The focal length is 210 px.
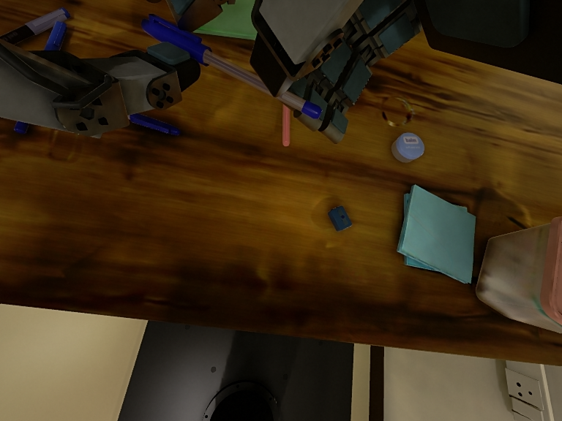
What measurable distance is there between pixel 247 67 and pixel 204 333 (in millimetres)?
602

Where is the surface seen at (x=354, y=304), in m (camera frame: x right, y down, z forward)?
(0.081, 0.104, 0.227)

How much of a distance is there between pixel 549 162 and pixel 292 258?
46.1 centimetres

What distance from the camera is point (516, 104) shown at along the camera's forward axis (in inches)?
14.32

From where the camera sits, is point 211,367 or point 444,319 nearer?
point 444,319

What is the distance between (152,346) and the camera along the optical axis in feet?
1.69

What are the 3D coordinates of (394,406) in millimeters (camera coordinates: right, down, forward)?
(433, 747, 783)

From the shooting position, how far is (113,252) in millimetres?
203

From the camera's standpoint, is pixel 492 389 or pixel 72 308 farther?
pixel 492 389

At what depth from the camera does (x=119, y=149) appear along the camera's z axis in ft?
0.76

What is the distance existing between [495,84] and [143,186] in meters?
0.59

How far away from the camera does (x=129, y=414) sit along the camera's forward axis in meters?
0.48

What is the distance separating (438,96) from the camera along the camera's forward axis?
0.34 metres

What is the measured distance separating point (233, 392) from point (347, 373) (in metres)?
0.31

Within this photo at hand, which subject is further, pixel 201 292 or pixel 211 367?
pixel 211 367

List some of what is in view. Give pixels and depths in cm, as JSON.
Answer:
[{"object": "box", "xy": [508, 286], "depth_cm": 22.1}, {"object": "black pen", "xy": [50, 17], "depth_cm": 25.0}]

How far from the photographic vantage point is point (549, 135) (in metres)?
0.36

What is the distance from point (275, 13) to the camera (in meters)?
0.09
